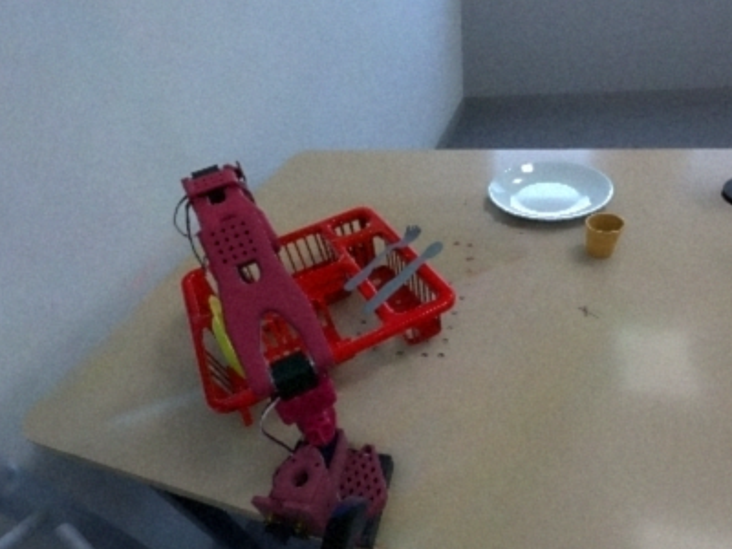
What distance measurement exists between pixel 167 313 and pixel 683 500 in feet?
2.24

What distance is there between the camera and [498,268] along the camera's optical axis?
0.62 metres

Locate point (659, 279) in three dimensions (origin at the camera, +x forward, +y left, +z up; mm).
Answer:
(538, -390, -13)

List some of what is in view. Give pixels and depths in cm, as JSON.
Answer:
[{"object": "red dish rack", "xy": [412, 313], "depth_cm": 48.1}, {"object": "white plate", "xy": [546, 183], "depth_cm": 76.8}]

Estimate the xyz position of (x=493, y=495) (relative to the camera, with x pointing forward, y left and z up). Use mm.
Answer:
(367, -120, -208)

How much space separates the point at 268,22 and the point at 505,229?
0.79 meters

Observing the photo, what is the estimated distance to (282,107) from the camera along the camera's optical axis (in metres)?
1.17

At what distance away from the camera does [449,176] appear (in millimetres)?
861

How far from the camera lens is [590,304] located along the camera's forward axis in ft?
1.73

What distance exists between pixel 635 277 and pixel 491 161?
16.18 inches

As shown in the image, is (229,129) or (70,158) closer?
(70,158)

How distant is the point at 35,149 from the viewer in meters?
0.65

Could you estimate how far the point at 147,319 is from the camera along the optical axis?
0.68 metres

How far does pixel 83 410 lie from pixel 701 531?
0.67 metres

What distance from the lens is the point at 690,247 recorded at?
0.57 m

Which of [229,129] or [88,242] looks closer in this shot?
[88,242]

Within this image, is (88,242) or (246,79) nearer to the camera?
(88,242)

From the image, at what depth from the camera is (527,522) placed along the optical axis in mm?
343
